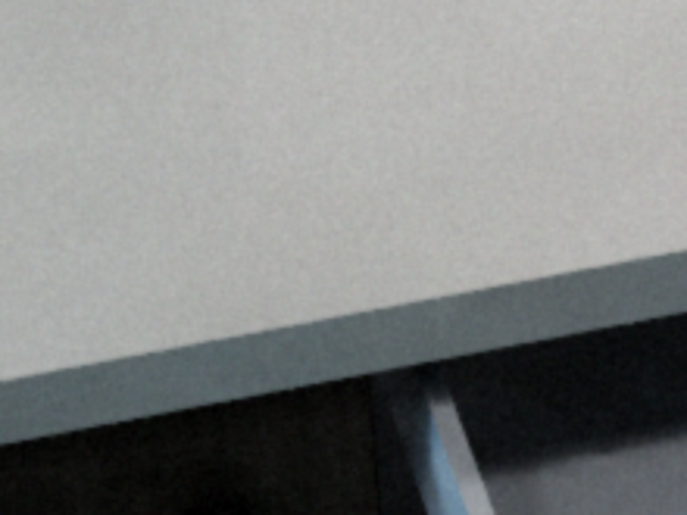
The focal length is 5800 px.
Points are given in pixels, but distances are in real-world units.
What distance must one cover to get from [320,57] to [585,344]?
21.1 cm

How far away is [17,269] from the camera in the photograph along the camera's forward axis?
283.6 centimetres

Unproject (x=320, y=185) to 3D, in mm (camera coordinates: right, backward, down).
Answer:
(-12, -2872, -36)

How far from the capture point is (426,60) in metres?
2.95

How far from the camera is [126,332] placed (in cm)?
279.3

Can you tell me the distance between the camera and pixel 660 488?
2.92 metres

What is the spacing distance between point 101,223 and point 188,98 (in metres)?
0.11

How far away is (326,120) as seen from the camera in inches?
114.69

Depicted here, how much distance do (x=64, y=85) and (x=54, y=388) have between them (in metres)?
0.23

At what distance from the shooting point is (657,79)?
292.1cm

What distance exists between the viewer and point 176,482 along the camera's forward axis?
2848mm

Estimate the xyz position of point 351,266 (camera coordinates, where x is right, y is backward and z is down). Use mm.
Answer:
(4, -2820, 5)

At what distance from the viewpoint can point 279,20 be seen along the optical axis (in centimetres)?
298.2

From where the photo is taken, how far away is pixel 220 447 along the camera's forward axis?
111.83 inches

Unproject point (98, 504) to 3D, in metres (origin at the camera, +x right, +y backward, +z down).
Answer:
(-0.120, -2.845, 0.121)

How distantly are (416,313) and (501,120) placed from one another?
14.7 cm

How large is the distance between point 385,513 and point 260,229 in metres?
0.55
